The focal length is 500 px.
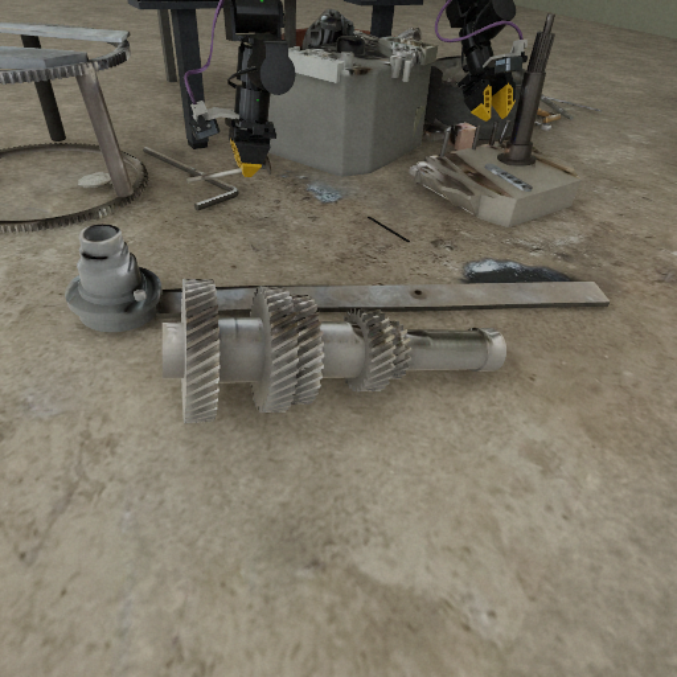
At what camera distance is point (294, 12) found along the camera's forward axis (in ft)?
5.25

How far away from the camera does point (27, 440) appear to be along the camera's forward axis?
1.880 feet

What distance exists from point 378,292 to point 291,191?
429mm

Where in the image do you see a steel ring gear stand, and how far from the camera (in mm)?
(62, 65), 816 mm

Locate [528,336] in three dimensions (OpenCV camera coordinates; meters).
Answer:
(0.294, -0.003, 0.782)

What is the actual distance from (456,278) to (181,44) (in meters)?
0.81

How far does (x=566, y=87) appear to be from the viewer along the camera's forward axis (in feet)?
6.70

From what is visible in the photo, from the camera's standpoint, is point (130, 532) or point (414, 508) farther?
point (414, 508)

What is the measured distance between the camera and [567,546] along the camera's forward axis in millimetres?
519

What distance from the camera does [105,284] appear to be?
68.1cm

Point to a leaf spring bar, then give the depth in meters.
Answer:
(477,299), 0.829 meters

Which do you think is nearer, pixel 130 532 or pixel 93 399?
pixel 130 532

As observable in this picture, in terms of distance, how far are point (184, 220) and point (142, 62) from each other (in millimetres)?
1286

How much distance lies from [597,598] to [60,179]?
120.4cm

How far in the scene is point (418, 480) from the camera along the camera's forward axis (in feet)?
1.86

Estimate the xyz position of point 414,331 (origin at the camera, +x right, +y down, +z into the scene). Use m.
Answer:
(0.098, -0.009, 0.648)

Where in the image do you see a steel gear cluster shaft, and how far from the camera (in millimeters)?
(366, 341), 592 millimeters

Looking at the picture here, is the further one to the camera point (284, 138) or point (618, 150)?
point (618, 150)

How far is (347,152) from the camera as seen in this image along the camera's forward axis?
3.844ft

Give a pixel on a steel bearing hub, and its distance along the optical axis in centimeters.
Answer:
(107,261), 66.8 centimeters

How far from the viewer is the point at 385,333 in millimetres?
594
